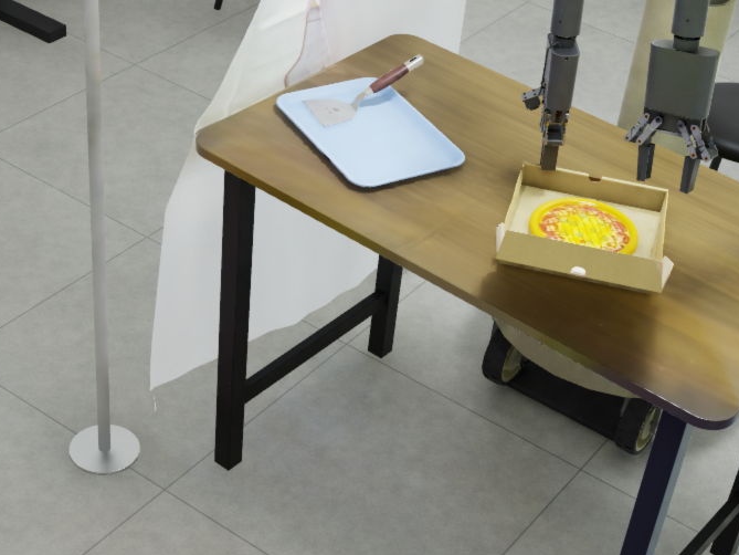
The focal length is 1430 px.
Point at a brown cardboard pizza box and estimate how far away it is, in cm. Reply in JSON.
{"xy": [654, 272], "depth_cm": 191.5}
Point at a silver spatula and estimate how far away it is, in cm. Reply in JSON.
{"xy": [326, 116], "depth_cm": 249.7}
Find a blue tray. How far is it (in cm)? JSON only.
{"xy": [383, 117], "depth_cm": 251.7}
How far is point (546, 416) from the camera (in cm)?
305.8
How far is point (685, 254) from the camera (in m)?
2.269
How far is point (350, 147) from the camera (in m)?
2.430
